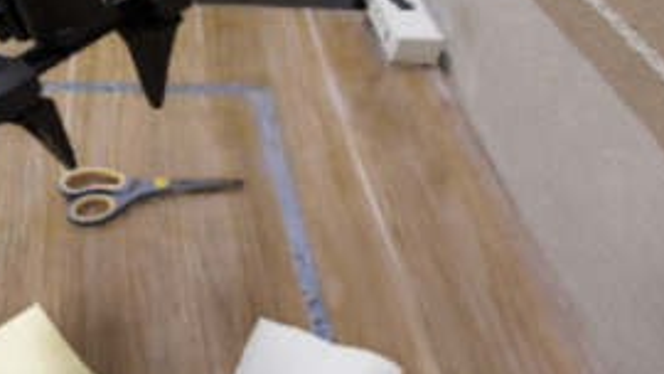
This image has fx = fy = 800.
depth of the grey scissors near 131,190
Answer in inches.
Depth: 33.9 in.
Pick the nearer of the surface at 60,129 and the small white box near 407,11.
That's the surface at 60,129.
How far from the grey scissors near 131,190 is the small white box near 407,11 in inches?
Around 20.8 in, point to point.
How far is the surface at 655,40 located from the surface at 114,230 in inches?
About 21.5 in.
i need the depth for the surface at 114,230
Answer in inches.
Around 32.5 in.
From this vantage point, how far off is the surface at 136,264 in inches?
I'd estimate 31.4 in.
how about the surface at 655,40, is it farther than 50 in from the camera
True or false?
False
Tell me how far into the scene the surface at 579,367 sits, measured from the camera. Answer in inches.
The surface at 579,367 sits about 31.5 in away.
